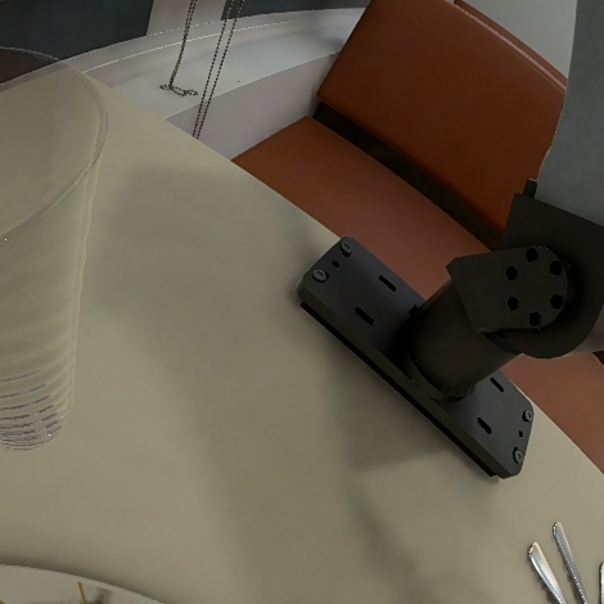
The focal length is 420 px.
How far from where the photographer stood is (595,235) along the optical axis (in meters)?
0.140

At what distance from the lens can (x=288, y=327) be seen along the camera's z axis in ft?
0.827

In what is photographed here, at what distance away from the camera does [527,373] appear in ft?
2.800

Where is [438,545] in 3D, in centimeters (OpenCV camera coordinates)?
(8.6, 14.2, 21.0)

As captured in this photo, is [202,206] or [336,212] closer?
[202,206]

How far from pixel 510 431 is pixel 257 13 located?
2.848 ft

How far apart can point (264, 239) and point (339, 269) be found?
57mm

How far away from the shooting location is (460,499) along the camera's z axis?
23.4 cm

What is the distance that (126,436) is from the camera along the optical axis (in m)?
0.176

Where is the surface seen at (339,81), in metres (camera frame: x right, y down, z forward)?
(0.112, -0.564, 0.966)

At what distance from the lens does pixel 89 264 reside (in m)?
0.218

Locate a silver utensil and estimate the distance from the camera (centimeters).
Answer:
(533, 549), 23.1 centimeters

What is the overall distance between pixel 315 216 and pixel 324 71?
471 mm

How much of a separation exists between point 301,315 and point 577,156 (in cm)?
18.2

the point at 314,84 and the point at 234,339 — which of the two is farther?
the point at 314,84

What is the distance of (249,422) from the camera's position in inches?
8.17

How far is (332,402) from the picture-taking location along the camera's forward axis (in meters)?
0.235

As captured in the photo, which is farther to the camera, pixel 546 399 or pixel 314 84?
pixel 314 84
